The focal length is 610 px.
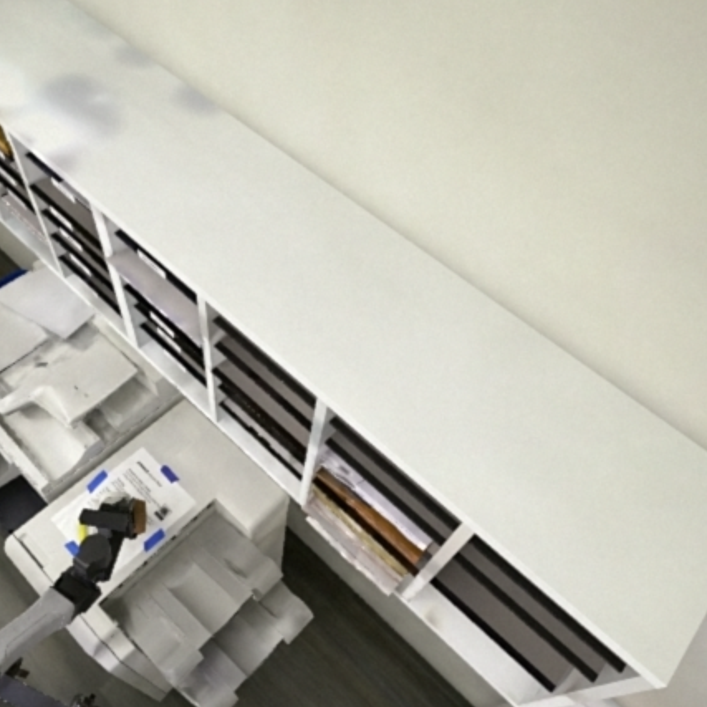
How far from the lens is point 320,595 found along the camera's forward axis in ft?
7.82

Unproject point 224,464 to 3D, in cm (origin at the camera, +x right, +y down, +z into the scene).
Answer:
(-34.1, 29.3, 158.1)

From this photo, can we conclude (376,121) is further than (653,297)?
Yes

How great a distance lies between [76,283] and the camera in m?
1.35

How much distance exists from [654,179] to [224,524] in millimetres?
1269

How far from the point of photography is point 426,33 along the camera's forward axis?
77.1 centimetres

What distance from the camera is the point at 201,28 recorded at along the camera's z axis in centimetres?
104.1

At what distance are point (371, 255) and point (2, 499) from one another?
4.286 ft

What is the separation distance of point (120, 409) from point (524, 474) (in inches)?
44.70

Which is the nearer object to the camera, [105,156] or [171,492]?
[105,156]

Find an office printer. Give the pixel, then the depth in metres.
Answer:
(38, 423), 1.544 metres

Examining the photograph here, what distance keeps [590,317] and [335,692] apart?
190.3cm

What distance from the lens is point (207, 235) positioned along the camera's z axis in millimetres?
945

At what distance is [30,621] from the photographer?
1.04m

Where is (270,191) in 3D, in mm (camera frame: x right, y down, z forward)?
(-139, -266, 1021)

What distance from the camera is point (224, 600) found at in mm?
1408

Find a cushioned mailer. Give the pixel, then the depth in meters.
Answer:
(379,520), 0.961 meters

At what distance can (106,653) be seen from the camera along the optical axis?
4.396ft

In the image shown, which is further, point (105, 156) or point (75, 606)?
point (75, 606)
